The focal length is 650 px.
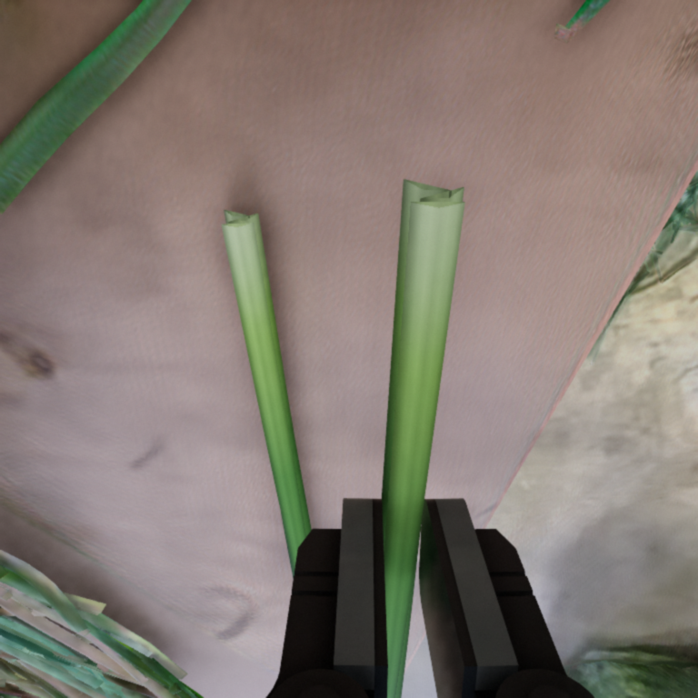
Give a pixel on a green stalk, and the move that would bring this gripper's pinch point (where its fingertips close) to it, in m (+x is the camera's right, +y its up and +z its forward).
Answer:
(425,223), offset (-0.001, 0.051, -0.038)

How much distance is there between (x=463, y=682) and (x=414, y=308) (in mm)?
46

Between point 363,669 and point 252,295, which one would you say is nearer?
point 363,669

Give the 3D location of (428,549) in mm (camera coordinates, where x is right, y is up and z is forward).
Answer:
(13, -33, 107)

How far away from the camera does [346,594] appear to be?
0.292 ft

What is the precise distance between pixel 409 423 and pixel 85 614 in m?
0.163

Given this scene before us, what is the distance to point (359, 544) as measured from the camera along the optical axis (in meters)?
0.099

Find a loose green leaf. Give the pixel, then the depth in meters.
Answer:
[92,73], 0.106 meters

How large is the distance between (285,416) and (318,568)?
0.183ft

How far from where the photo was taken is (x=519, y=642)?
86 millimetres

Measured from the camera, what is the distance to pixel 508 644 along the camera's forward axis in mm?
81

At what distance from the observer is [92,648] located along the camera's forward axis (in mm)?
216

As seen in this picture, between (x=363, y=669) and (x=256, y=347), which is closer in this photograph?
(x=363, y=669)

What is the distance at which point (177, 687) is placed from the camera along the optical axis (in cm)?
23.0

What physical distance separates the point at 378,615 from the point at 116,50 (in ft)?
0.309

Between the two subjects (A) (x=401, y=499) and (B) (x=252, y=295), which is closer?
(A) (x=401, y=499)

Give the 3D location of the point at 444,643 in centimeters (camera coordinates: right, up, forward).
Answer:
(1.4, -4.2, 9.2)

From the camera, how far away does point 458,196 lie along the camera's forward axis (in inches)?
2.91

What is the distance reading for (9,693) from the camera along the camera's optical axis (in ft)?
0.773
